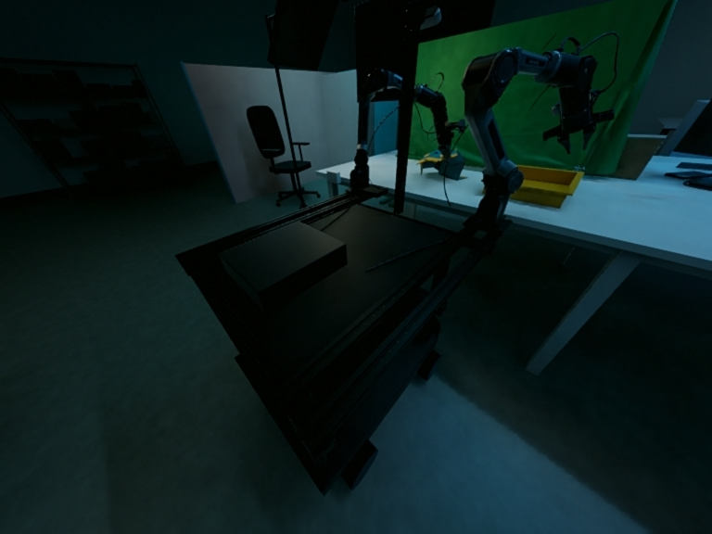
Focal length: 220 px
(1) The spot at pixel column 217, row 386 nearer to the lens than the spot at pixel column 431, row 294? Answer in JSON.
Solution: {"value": false}
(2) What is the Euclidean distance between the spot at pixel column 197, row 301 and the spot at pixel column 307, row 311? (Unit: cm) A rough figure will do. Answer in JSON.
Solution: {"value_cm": 147}
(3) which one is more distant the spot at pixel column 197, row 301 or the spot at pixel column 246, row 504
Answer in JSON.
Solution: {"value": "spot at pixel column 197, row 301"}
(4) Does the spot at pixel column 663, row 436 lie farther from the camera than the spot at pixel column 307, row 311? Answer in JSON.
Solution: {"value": true}
